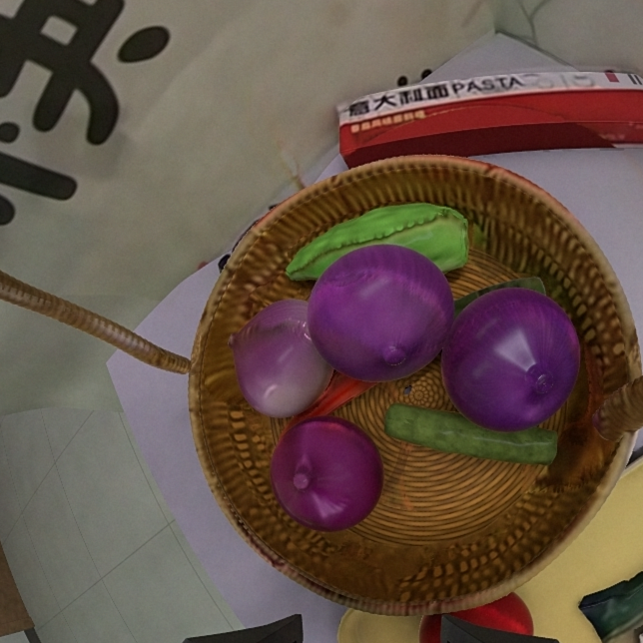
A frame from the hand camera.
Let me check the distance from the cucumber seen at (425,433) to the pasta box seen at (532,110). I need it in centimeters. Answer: 26.0
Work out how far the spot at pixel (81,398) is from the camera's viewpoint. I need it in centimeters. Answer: 41.8
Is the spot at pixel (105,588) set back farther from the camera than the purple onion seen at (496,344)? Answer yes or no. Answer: Yes
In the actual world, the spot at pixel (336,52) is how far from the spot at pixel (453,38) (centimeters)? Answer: 14.2
